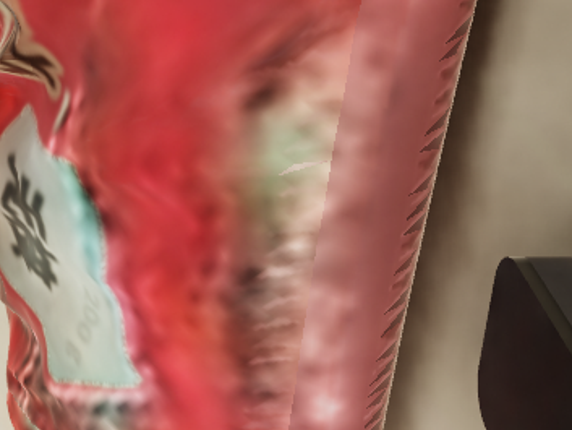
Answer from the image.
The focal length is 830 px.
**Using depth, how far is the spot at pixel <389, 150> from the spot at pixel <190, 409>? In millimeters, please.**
51

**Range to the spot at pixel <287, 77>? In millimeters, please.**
97

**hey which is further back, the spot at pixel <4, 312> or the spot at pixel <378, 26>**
spot at pixel <4, 312>

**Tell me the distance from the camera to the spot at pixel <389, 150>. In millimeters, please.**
101

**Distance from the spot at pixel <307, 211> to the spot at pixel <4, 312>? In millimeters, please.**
213

